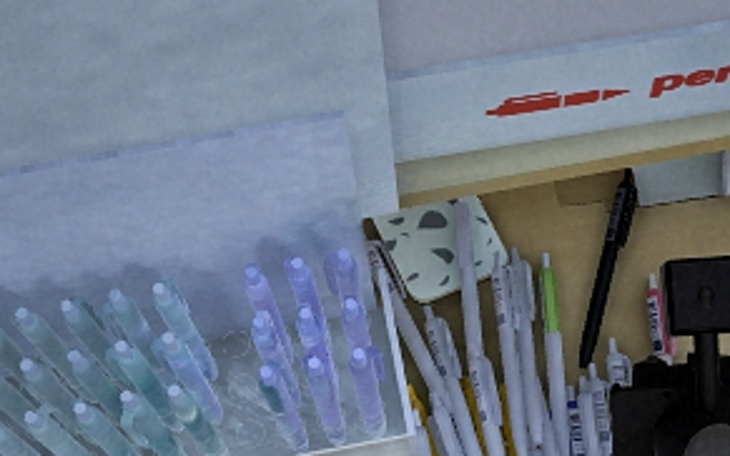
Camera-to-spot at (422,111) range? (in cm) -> About 65 centimeters.
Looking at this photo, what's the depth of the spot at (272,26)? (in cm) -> About 52 centimeters.
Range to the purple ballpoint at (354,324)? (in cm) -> About 66 centimeters.
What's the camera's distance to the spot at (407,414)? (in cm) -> About 73 centimeters.
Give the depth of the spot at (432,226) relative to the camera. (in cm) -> About 101 centimeters.
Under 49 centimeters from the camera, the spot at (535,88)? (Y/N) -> N.
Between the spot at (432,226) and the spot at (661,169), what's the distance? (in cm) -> About 16 centimeters.
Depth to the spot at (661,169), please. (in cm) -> About 102 centimeters.
